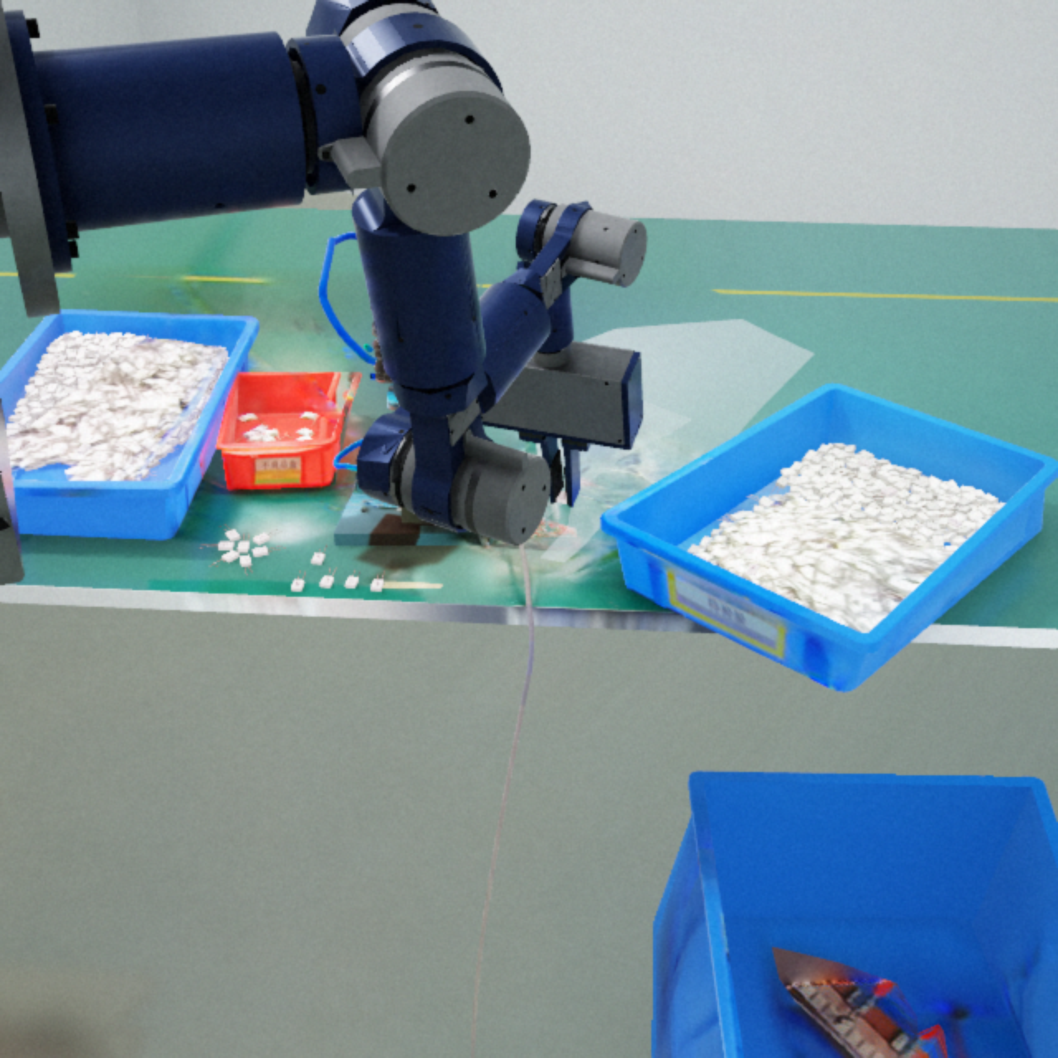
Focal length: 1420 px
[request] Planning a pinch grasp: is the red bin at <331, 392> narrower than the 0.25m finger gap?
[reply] Yes.
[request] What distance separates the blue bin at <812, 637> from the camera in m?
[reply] About 1.30m.
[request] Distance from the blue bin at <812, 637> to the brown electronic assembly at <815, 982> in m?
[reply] About 0.53m.
